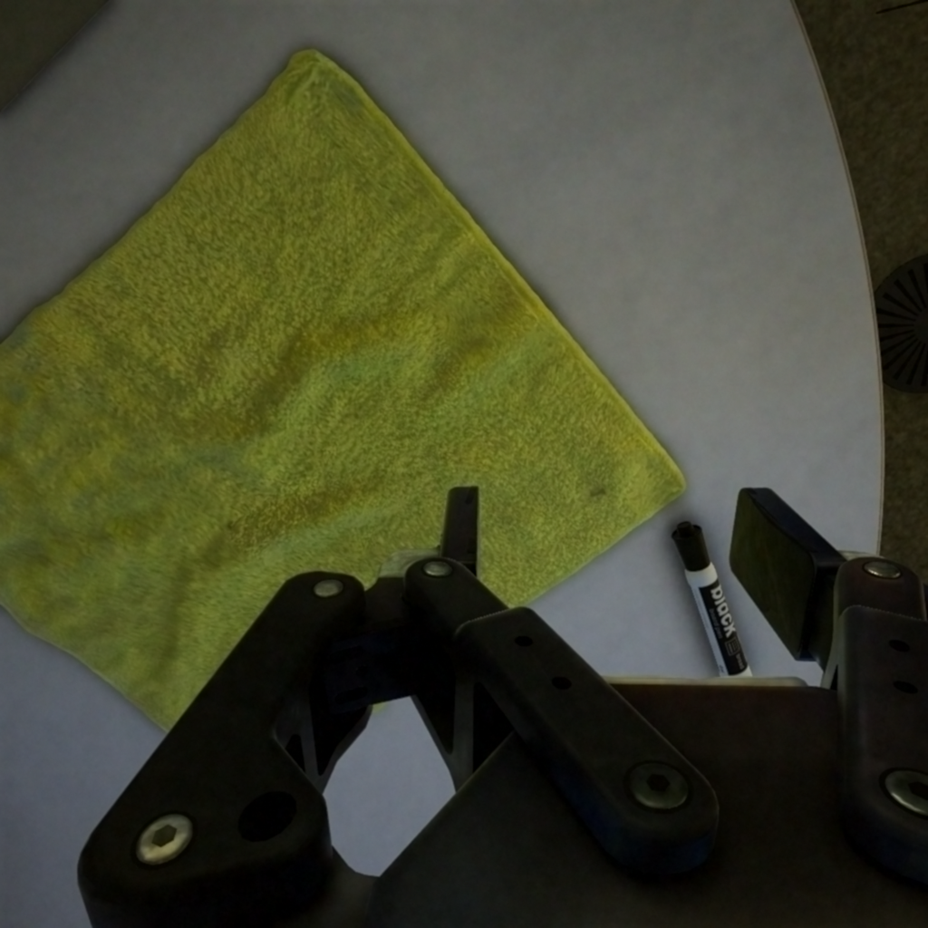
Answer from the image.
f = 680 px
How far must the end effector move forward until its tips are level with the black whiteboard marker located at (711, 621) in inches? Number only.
8

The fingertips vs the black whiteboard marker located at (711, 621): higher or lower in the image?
higher

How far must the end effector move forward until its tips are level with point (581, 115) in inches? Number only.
10

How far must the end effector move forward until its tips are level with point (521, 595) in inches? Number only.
8

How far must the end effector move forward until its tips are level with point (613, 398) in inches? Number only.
9

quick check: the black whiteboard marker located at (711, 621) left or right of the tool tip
right

